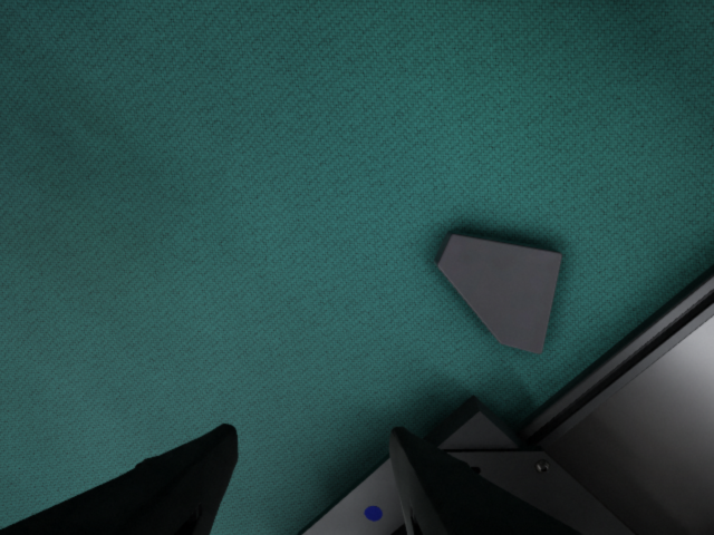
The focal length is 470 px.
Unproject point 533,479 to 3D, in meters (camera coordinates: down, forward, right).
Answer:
(0.120, 0.267, 0.100)

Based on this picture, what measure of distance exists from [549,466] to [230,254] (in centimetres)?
21.7

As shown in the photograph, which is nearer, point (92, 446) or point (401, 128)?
point (401, 128)

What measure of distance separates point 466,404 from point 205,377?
6.38 inches

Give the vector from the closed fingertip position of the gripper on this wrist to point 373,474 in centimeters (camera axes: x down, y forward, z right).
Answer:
(7.3, 14.4, 2.1)

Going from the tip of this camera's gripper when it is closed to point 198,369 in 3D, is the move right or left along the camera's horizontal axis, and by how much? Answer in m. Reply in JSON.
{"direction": "left", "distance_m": 0.089}

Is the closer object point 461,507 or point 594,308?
point 461,507

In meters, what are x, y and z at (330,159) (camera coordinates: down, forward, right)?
(-0.060, 0.264, -0.015)

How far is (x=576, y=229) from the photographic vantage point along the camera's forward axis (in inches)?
10.51

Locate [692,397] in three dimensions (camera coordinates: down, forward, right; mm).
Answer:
(79, 290, 205)

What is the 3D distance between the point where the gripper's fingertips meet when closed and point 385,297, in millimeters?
160

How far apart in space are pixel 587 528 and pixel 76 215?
0.348m

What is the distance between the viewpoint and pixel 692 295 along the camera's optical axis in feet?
0.839

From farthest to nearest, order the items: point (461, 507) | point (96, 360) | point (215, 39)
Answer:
1. point (96, 360)
2. point (215, 39)
3. point (461, 507)

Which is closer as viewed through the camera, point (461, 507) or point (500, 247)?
point (461, 507)

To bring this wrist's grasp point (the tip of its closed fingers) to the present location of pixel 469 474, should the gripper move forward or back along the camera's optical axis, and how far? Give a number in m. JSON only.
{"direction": "back", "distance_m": 0.034}

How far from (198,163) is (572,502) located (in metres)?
0.286

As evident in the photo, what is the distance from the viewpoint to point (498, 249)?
0.848 ft

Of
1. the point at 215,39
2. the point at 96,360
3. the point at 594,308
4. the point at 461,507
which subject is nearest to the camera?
the point at 461,507

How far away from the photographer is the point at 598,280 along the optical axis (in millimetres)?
273

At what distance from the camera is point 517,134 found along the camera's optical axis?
0.256 metres

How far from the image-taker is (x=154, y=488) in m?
0.087

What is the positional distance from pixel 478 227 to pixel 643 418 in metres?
0.162

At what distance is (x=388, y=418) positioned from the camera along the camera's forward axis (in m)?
0.302

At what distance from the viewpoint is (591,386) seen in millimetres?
271

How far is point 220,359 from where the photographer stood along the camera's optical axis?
0.976ft

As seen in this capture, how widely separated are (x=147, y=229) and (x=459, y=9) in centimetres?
21.0
